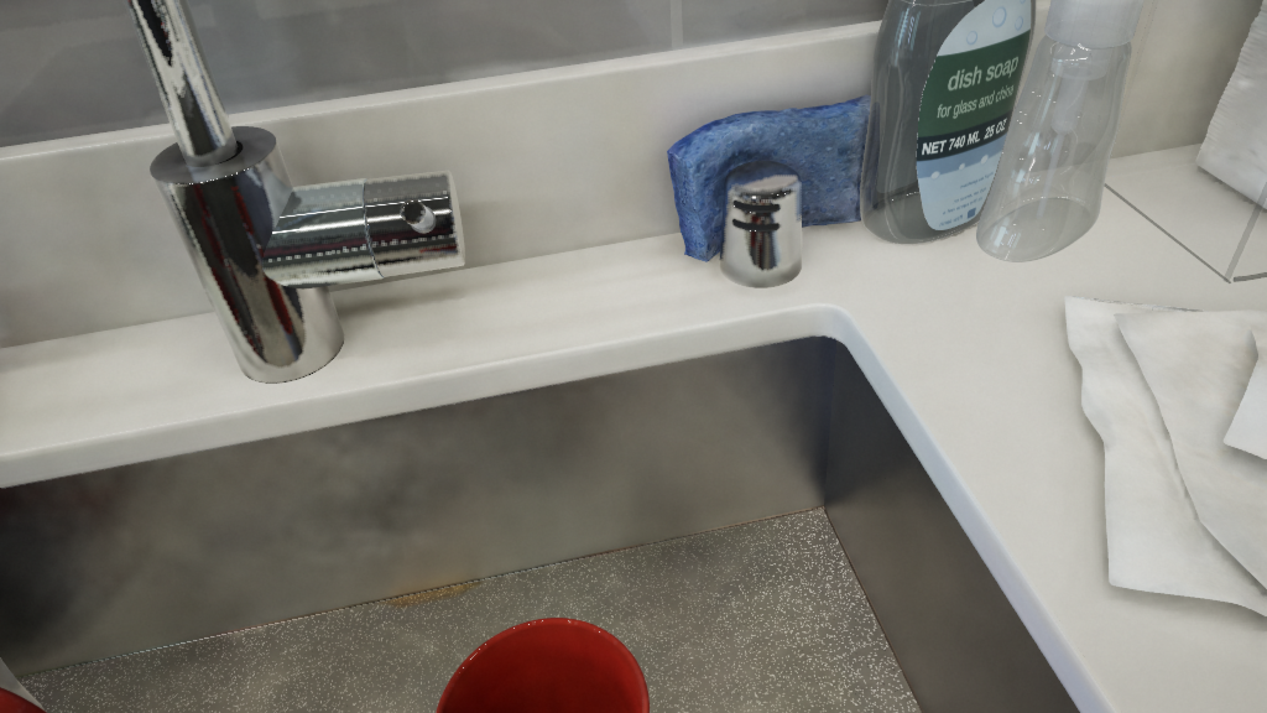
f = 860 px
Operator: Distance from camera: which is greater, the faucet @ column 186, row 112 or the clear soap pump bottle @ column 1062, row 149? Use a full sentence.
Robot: Depth comparison of the faucet @ column 186, row 112 and the clear soap pump bottle @ column 1062, row 149: the farther is the clear soap pump bottle.
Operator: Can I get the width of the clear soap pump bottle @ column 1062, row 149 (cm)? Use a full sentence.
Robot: The clear soap pump bottle @ column 1062, row 149 is roughly 5.5cm across.
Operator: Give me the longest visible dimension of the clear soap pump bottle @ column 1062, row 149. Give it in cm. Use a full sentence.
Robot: The real-world length of the clear soap pump bottle @ column 1062, row 149 comes to approximately 10.7cm.
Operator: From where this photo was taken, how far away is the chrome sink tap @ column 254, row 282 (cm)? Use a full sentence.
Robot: The chrome sink tap @ column 254, row 282 appears at a camera distance of 38.6cm.
